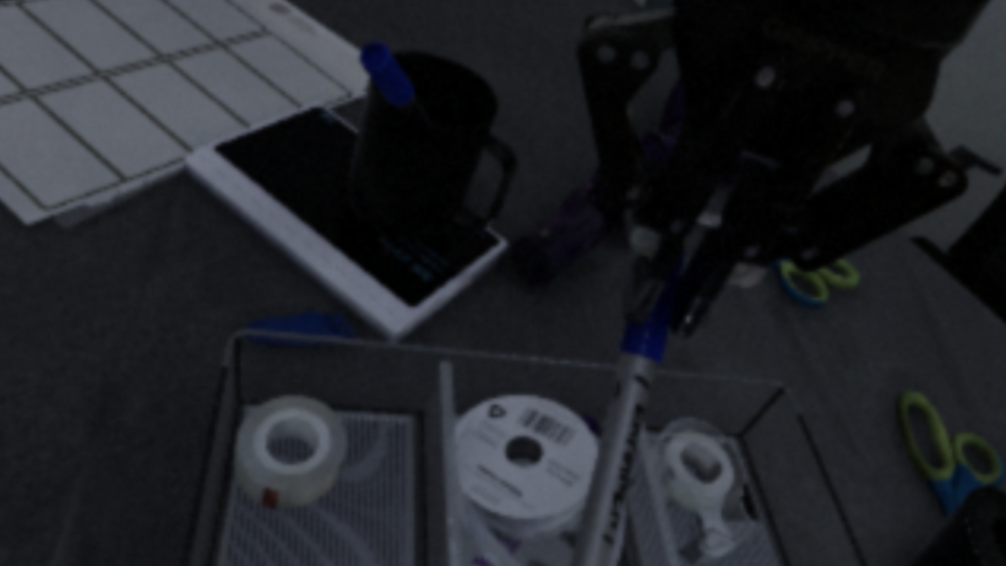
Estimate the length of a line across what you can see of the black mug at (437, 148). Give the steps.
Physical size ≈ 12.2 cm
Edge pixels: (419, 239), (455, 60)
Size in the image = √((455 - 419)² + (239 - 60)²) = 183 px
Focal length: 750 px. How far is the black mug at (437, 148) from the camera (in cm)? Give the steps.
Distance from the camera = focal length · physical size / size in the image = 750 · 12.2 / 183 = 50.0 cm
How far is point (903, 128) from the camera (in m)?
0.235
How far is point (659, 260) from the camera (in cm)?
25.8
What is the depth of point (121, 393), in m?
0.386
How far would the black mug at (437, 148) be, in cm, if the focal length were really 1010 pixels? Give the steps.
Distance from the camera = focal length · physical size / size in the image = 1010 · 12.2 / 183 = 67.3 cm
